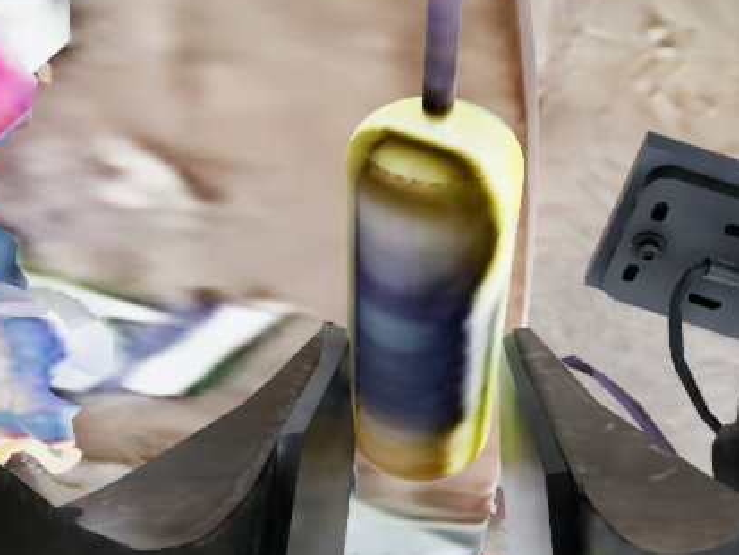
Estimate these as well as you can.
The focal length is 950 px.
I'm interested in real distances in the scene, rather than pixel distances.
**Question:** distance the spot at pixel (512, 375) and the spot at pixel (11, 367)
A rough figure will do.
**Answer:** About 0.17 metres.

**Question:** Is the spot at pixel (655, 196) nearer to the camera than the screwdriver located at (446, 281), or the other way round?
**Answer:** The screwdriver located at (446, 281).

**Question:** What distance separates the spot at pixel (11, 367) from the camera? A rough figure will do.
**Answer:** About 0.25 metres.

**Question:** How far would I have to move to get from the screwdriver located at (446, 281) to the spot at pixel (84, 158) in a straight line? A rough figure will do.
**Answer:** About 0.13 metres.

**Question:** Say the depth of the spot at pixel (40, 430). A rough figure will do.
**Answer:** About 0.26 metres.

